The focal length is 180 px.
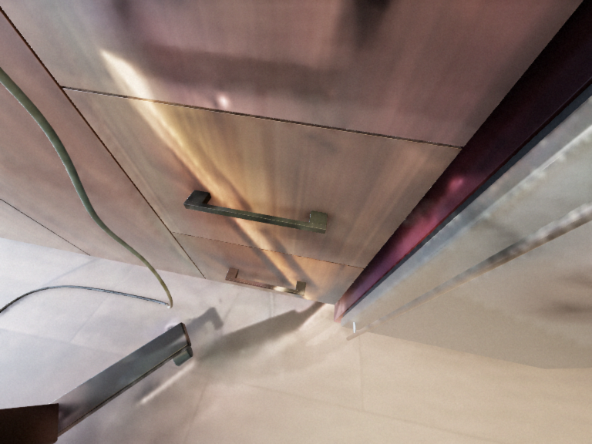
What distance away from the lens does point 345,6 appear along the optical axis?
0.127 meters

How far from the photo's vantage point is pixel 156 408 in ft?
1.623

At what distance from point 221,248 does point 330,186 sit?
12.20 inches

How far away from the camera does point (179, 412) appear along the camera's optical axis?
493 mm

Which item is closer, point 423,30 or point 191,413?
point 423,30

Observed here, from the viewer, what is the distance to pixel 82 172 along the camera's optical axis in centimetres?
30.8

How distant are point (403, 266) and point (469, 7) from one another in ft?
0.901

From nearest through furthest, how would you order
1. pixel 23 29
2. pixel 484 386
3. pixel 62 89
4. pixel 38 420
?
pixel 23 29
pixel 62 89
pixel 38 420
pixel 484 386

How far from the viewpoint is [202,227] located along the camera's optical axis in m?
0.375

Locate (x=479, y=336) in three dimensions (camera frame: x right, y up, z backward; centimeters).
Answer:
(42.2, -26.3, -41.9)

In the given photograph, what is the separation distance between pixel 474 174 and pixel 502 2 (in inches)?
5.10

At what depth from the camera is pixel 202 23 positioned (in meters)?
0.146

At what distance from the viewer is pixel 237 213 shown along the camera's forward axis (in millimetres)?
268

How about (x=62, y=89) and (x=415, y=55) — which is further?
(x=62, y=89)

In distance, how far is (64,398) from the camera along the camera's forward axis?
436mm

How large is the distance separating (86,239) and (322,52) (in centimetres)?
75.9

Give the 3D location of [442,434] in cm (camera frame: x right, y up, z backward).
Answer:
(40.6, -58.7, -50.4)
